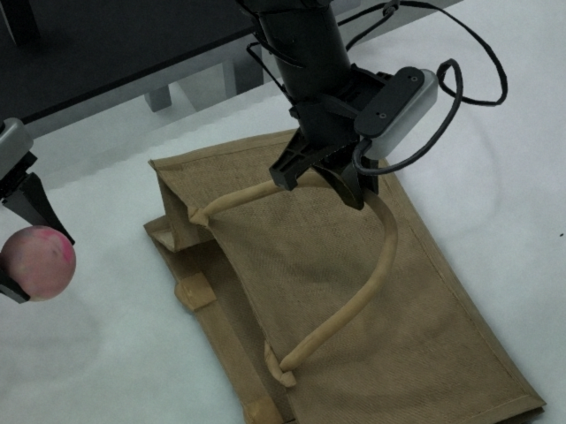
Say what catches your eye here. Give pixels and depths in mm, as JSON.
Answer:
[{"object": "pink ball", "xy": [52, 264], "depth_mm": 838}]

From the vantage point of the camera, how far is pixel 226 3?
1147 mm

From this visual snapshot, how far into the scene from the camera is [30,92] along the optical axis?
107.4cm

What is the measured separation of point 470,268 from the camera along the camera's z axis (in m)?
1.011

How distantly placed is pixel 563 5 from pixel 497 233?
372 millimetres

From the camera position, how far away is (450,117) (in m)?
0.725

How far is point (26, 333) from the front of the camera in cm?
98.3

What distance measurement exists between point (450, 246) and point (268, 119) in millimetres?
269

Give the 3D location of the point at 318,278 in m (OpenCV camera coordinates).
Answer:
(0.035, 0.065, 0.936)

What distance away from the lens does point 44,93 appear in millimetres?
1072

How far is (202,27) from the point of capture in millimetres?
1124

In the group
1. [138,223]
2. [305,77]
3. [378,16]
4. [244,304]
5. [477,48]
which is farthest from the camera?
[378,16]

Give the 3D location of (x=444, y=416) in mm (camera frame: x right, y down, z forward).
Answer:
(144, 183, 860)

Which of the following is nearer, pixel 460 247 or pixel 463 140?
pixel 460 247

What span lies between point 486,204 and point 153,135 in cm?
39.1

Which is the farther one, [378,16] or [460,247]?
[378,16]

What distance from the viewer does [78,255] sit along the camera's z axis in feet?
3.399

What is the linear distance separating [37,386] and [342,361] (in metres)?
0.308
